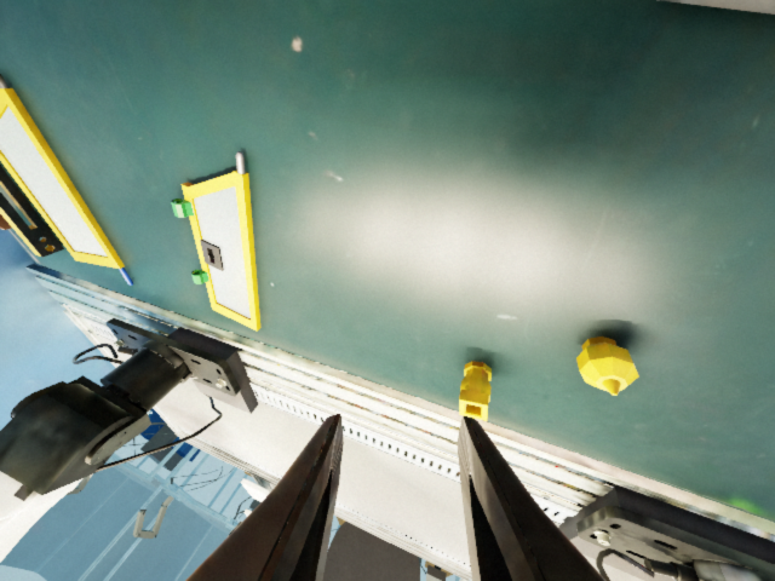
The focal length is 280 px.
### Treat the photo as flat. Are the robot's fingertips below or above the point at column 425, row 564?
Above.

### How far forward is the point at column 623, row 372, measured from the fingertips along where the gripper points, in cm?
5.5cm.

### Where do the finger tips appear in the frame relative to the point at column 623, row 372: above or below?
Below.

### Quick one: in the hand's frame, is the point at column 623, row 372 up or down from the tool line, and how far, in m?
0.019m down.

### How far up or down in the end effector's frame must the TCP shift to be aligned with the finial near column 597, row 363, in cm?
1.9cm down.

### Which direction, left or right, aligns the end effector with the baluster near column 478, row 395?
Right.

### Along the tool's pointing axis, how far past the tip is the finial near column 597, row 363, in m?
0.061m.

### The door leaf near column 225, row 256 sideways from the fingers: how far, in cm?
15.2cm to the left.

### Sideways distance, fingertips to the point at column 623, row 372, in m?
0.118m to the right.

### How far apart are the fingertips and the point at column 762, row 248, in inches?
6.7in.

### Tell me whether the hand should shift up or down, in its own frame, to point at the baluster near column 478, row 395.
Down.

